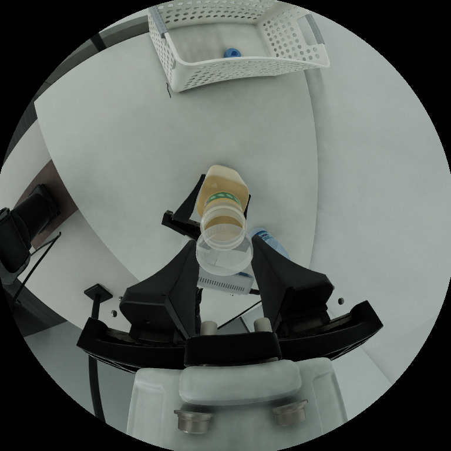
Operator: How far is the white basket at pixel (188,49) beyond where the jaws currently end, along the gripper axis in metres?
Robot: About 0.188 m.
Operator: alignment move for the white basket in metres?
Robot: 0.057 m left and 0.277 m up to line up with the white basket.
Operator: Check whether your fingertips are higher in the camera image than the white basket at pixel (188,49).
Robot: No.
